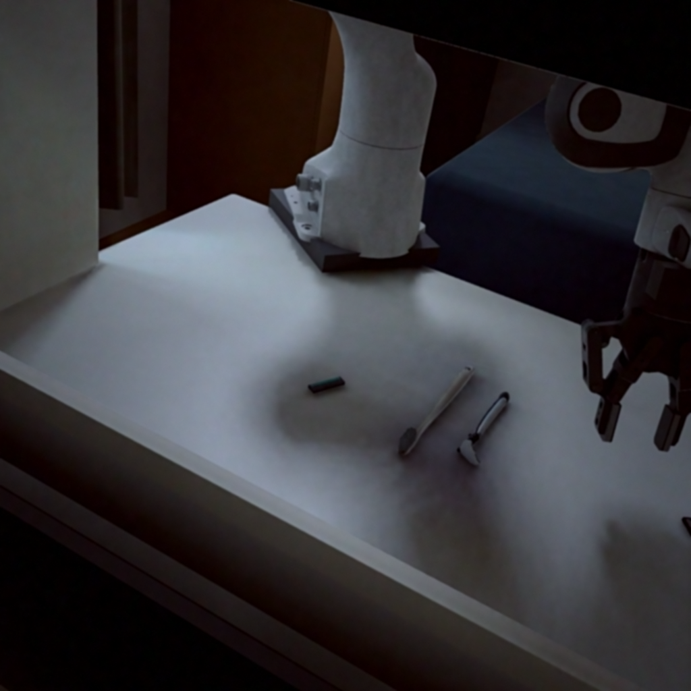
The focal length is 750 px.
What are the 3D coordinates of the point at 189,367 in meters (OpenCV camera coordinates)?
(-0.156, 0.022, 0.751)

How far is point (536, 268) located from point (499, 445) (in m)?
1.228

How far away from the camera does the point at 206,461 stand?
508mm

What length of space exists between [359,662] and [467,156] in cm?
170.5

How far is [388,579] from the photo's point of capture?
452 mm

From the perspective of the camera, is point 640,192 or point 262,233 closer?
point 262,233

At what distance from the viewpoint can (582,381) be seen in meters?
0.837

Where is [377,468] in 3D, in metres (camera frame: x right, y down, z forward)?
(0.029, 0.110, 0.670)

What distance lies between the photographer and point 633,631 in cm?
56.4

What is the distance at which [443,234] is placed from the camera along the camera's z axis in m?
1.951

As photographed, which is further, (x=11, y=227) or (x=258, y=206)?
(x=258, y=206)

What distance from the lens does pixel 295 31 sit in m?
2.194

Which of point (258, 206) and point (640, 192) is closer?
point (258, 206)

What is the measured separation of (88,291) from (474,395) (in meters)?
0.440

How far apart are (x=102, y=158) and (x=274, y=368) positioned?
5.662ft

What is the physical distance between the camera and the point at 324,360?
795 mm

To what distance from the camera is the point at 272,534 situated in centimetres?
48.7
